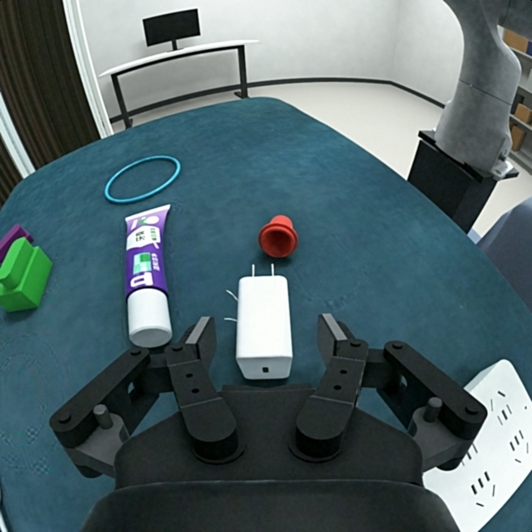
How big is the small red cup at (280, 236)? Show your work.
Actual size ~ 3.2 cm
Opposite edges: (264, 251), (292, 226)
Size in pixels = sqrt((292 - 264)**2 + (251 - 226)**2) = 38 px
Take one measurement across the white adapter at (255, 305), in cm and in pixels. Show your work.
Actual size ~ 7.4 cm
Opposite edges: (253, 264), (261, 378)
Size in pixels = sqrt((261 - 253)**2 + (378 - 264)**2) = 114 px
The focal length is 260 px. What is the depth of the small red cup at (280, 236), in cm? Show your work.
Depth = focal length * actual size / size in pixels = 260 * 3.2 / 38 = 21.9 cm
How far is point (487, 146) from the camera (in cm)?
29.6
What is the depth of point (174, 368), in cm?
8.2
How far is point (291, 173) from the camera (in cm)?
31.3
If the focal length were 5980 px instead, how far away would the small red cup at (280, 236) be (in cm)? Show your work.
Depth = focal length * actual size / size in pixels = 5980 * 3.2 / 38 = 503.6 cm
